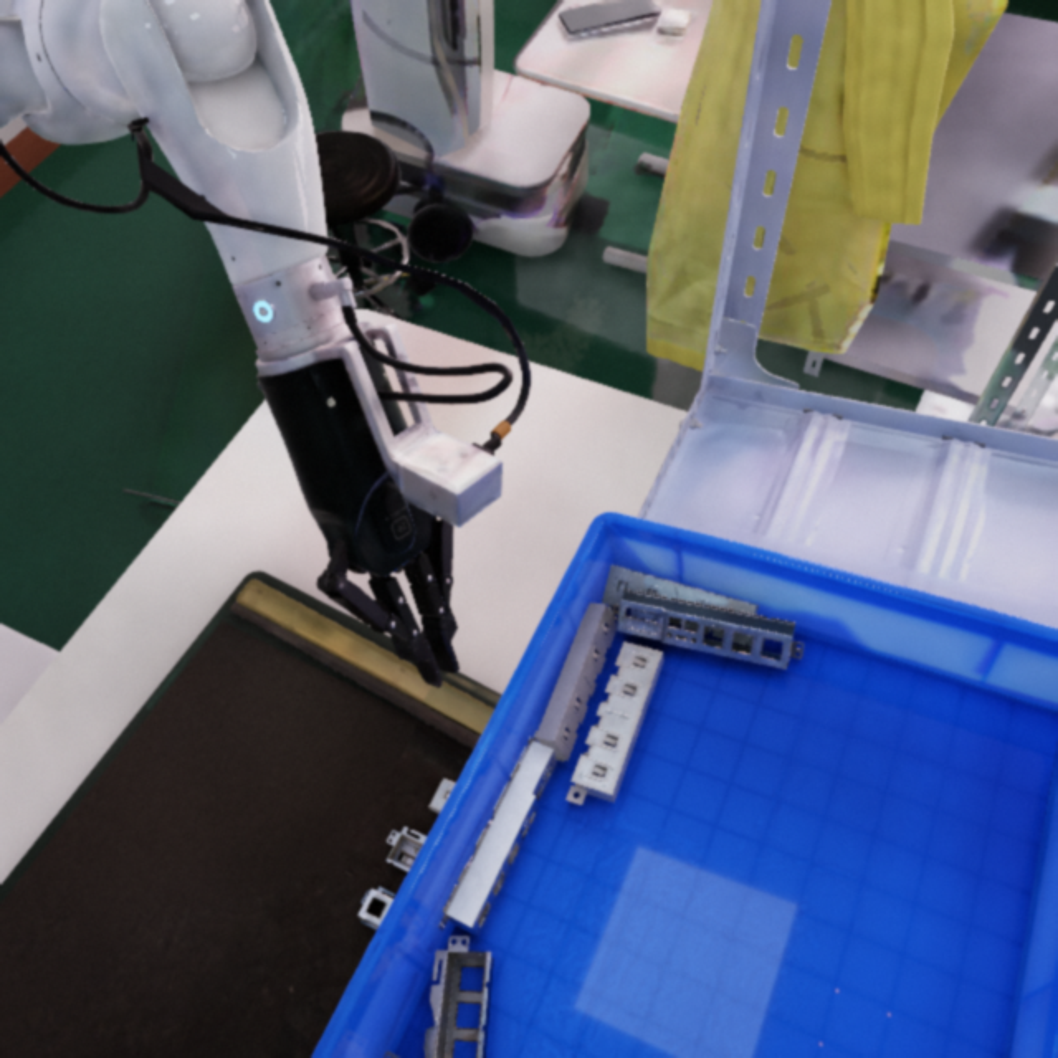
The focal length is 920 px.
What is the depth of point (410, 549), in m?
0.627
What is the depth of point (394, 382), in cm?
127.0
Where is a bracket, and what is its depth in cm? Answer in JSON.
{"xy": [478, 898], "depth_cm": 57.7}
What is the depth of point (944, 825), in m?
0.582
